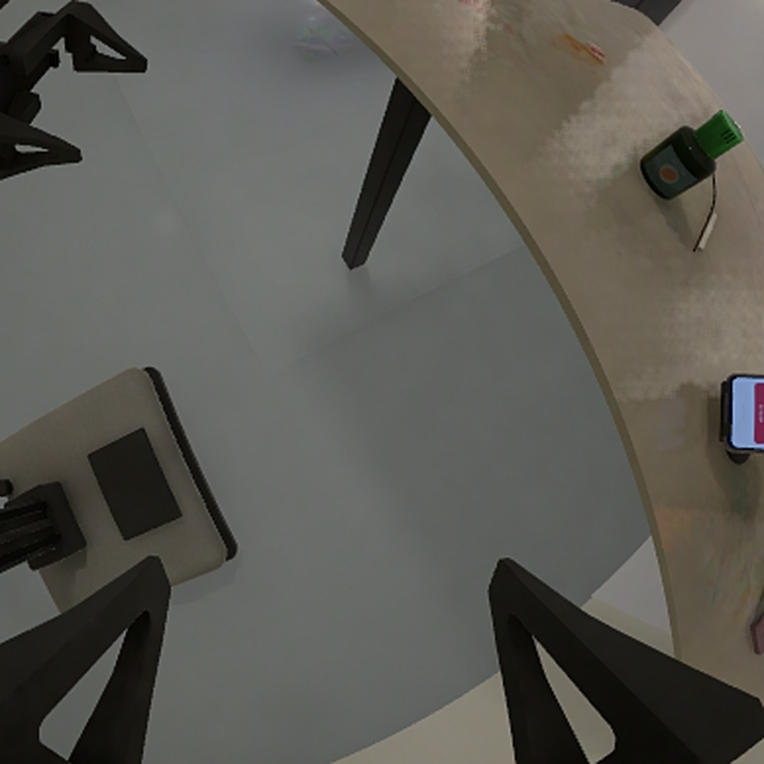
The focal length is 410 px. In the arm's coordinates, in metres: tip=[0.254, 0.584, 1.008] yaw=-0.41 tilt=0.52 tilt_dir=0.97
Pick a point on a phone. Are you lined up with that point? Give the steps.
Phone: pixel (757, 413)
Where the gripper would land: (295, 449)
Gap right in the image ≈ 0.432 m
Gap up in the image ≈ 0.046 m
Image right, in the arm's axes = (cos(yaw), sin(yaw)) = (cos(-0.41), sin(-0.41)) = (0.917, -0.399)
Image up, in the arm's axes = (-sin(yaw), cos(yaw)) = (0.399, 0.917)
Move = gap right · image right + gap up · image up = 0.432 · (0.917, -0.399) + 0.046 · (0.399, 0.917) = (0.414, -0.130) m
Target = tip + move = (0.254, 0.584) + (0.414, -0.130) = (0.668, 0.454) m
Length of the move = √(0.414² + (-0.130)²) = 0.434 m
Lined up (within 0.02 m)? 0.434 ≥ 0.02, so no
